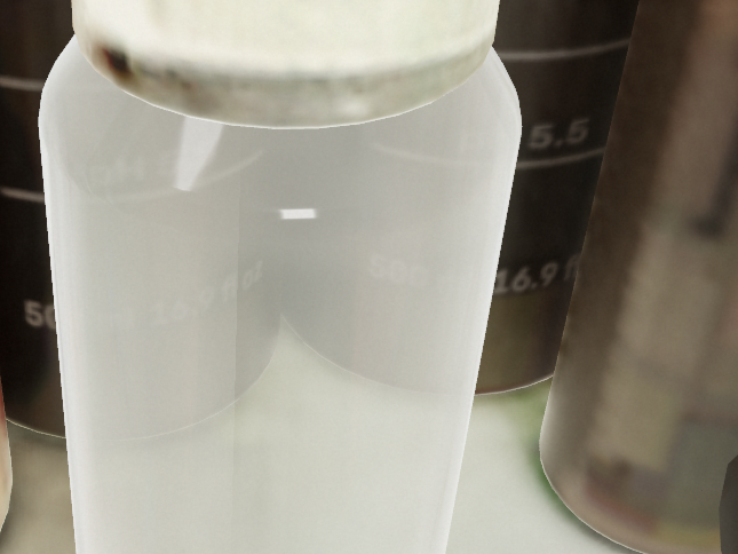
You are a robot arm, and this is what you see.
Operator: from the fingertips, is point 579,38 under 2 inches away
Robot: nope
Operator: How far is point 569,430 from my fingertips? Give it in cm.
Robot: Point 569,430 is located 12.5 centimetres from the end effector's fingertips.
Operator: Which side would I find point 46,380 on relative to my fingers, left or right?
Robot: From the hand's current position, point 46,380 is to the left.
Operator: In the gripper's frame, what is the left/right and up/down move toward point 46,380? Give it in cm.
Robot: To line the gripper up with point 46,380 in its own frame, it should move 3.0 centimetres left and 5.9 centimetres down.
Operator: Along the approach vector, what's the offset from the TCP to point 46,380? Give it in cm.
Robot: Projected onto the approach axis, the distance from the fingertips to point 46,380 comes to 11.0 centimetres.
